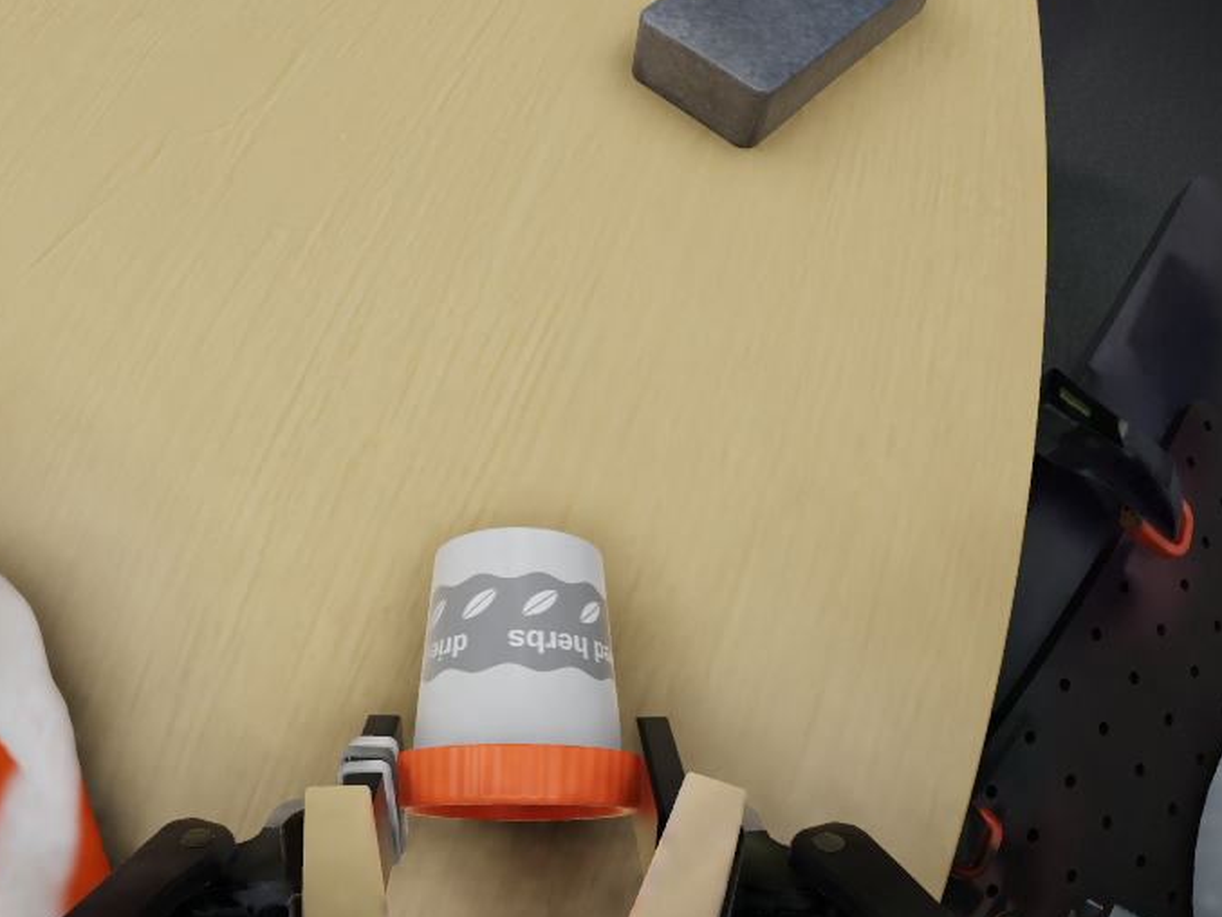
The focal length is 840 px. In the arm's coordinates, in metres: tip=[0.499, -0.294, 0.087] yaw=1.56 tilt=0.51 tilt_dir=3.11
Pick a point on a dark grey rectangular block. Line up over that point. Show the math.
Dark grey rectangular block: at (731, 37)
Going straight down, the gripper lands at: (518, 753)
Error right in the picture ≈ 0.062 m
Error up in the picture ≈ 0.202 m
Picture right, in the arm's axes = (cos(yaw), sin(yaw)) = (cos(1.56), sin(1.56)) = (0.011, 1.000)
Picture up, in the arm's axes = (-sin(yaw), cos(yaw)) = (-1.000, 0.011)
Move = error right × picture right + error up × picture up = 0.062 × (0.011, 1.000) + 0.202 × (-1.000, 0.011) = (-0.201, 0.064) m
New position = tip + move = (0.499, -0.294) + (-0.201, 0.064) = (0.298, -0.230) m
Length of the move = √((-0.201)² + 0.064²) = 0.211 m
Lined up before moving (within 0.02 m)? 0.211 ≥ 0.02, so no
